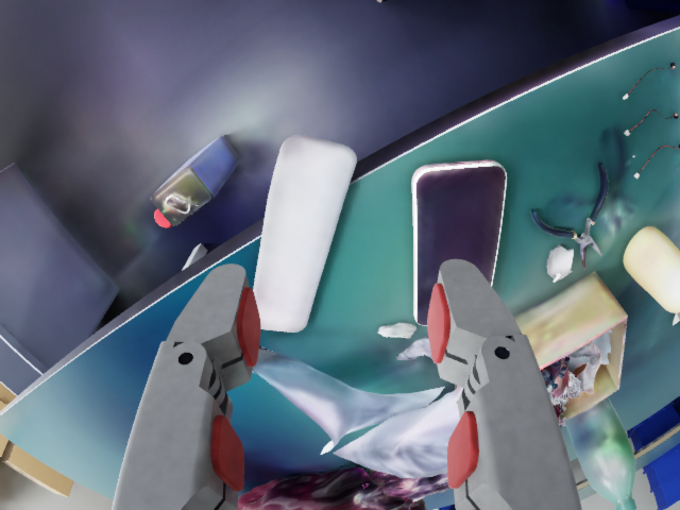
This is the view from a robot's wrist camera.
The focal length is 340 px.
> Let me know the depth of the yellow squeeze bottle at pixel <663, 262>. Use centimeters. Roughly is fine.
Somewhere near 23cm.
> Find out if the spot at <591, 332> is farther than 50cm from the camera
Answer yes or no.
No.
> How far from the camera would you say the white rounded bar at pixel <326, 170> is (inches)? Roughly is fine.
About 9in.
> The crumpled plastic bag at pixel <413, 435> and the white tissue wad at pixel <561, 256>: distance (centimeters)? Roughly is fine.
About 25cm, straight-line.
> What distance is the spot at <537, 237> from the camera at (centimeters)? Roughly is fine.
It's about 28cm away.
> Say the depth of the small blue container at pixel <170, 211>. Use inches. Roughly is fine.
31in.
